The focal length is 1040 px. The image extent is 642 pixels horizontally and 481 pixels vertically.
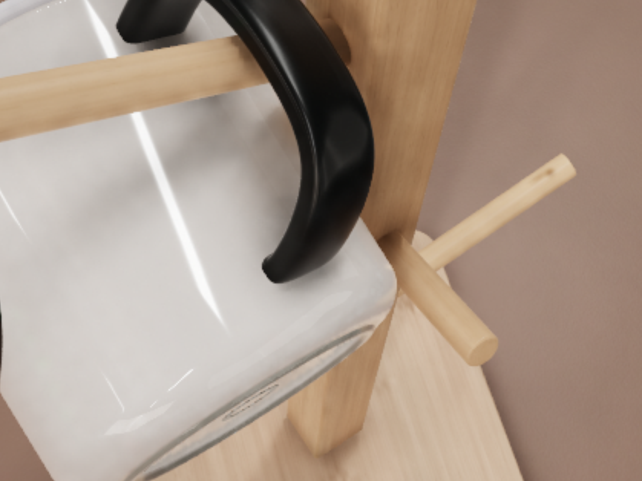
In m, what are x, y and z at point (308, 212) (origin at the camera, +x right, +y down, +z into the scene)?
(-0.002, -0.005, 0.187)

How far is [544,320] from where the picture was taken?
51.6cm

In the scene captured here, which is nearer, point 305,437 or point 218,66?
point 218,66

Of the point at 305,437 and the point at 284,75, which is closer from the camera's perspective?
the point at 284,75

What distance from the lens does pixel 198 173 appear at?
0.206m

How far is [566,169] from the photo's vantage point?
1.160 feet

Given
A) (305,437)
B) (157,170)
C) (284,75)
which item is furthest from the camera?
(305,437)

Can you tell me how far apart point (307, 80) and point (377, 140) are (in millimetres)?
47

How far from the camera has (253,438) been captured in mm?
473

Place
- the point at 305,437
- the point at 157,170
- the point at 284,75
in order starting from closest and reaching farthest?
the point at 284,75, the point at 157,170, the point at 305,437

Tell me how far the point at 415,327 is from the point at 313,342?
29.8cm

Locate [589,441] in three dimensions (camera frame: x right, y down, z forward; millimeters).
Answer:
(128, 97, 489)

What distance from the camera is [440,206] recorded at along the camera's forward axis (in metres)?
0.542

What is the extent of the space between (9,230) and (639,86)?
45.6 centimetres

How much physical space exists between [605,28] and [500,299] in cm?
19.1

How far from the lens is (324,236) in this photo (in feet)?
0.636

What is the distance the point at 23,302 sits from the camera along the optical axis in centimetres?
20.6

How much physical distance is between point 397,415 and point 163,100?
0.324m

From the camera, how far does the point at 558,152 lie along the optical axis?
1.837 ft

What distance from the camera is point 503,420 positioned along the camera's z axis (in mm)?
492

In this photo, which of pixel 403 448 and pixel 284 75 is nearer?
pixel 284 75

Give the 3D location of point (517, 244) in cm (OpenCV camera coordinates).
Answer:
(10.2, 0.2, 53.4)
